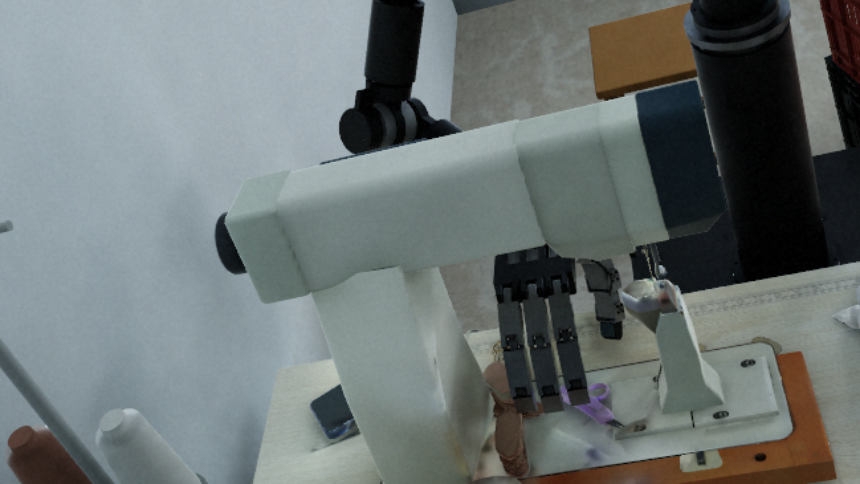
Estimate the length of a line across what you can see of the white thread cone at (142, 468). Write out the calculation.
Real span ≈ 5.7 cm
Endpoints: (120, 483), (172, 449)
Span in the image = sqrt((172 - 120)^2 + (483 - 449)^2) = 62 px
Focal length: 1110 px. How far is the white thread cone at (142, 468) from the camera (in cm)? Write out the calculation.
Distance from the camera = focal length * real span / span in the image = 1110 * 5.7 / 62 = 102.0 cm
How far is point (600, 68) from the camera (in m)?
2.679
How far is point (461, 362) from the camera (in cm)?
141.0
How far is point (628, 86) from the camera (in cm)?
259.1
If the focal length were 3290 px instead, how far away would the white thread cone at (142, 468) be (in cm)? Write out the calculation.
Distance from the camera = focal length * real span / span in the image = 3290 * 5.7 / 62 = 302.5 cm
